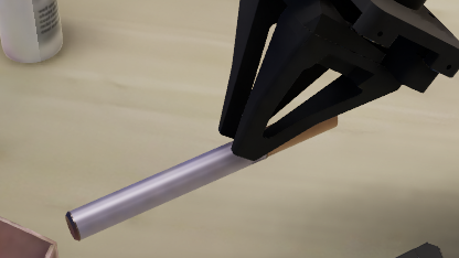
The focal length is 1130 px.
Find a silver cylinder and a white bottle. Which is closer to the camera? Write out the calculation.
Silver cylinder: pixel (76, 218), depth ≈ 48.3 cm
White bottle: pixel (19, 2), depth ≈ 70.7 cm
Depths: 48.3 < 70.7
Closer: silver cylinder
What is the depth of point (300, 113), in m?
0.505
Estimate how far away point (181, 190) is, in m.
0.501
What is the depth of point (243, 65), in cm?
50.0
